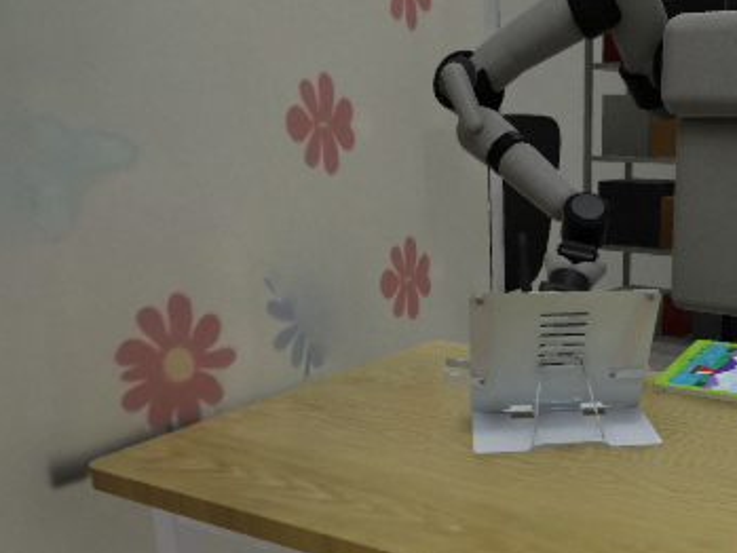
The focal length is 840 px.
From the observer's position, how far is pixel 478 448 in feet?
2.912

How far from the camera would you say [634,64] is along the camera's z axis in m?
1.195

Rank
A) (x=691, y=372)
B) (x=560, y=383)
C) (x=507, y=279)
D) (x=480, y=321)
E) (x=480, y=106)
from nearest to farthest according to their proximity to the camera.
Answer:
(x=480, y=321) < (x=560, y=383) < (x=691, y=372) < (x=480, y=106) < (x=507, y=279)

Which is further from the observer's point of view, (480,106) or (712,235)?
(480,106)

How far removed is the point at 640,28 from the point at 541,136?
151.7cm

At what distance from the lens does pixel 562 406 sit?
3.233 feet

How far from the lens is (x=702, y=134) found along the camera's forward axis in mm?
1124

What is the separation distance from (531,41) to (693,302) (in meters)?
0.435

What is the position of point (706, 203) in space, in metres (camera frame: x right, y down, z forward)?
(0.465, -0.110, 1.131)

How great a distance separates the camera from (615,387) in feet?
3.149

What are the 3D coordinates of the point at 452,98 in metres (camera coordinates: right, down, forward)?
(0.118, -0.252, 1.230)

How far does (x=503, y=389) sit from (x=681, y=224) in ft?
1.334

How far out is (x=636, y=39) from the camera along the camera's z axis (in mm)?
1162

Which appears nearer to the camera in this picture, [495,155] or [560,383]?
[560,383]

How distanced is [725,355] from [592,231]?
25.1cm

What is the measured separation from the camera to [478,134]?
1.215 m

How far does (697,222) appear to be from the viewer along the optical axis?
114.4cm
